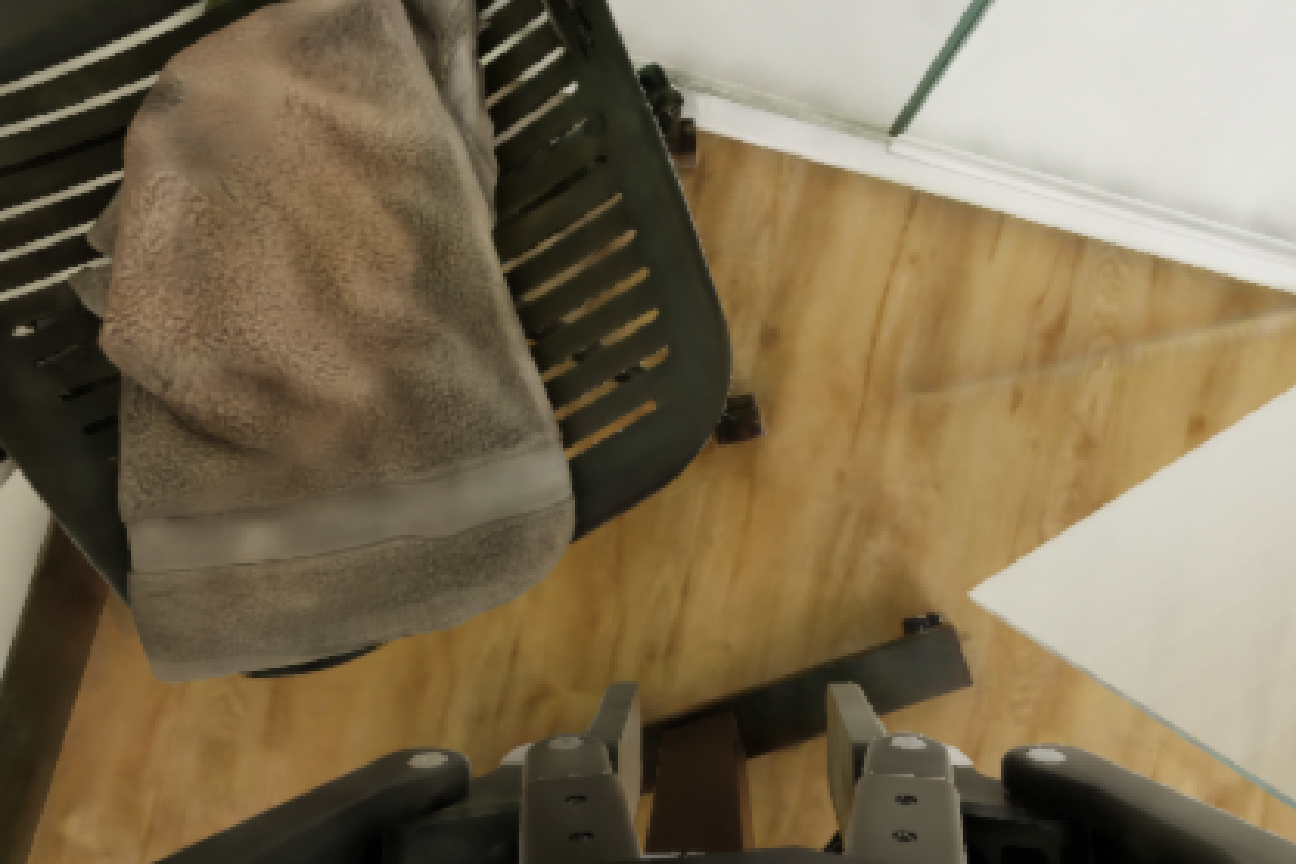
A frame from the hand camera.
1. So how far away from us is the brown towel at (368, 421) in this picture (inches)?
Approx. 20.1 in
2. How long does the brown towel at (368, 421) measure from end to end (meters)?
Approx. 0.366 m
